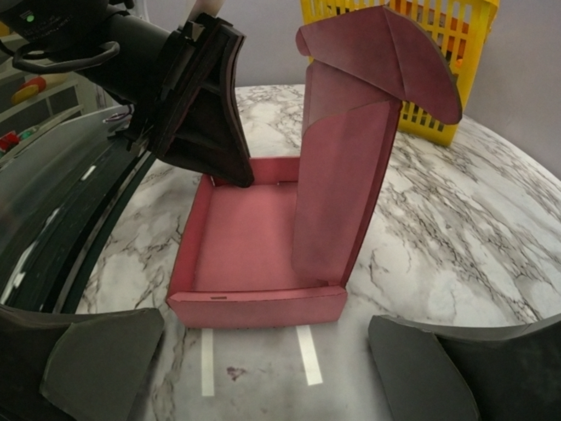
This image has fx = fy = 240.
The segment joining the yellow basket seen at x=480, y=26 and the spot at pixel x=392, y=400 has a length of 0.37 meters.
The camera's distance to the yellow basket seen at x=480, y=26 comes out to 0.16 meters.
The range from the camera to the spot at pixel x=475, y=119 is 0.48 meters.
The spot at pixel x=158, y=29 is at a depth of 0.11 meters.
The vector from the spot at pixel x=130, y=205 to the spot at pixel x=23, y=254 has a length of 0.13 meters.
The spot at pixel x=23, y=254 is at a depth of 0.13 meters.
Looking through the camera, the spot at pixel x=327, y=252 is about 0.09 meters away.
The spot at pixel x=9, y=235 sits 0.15 meters from the camera.
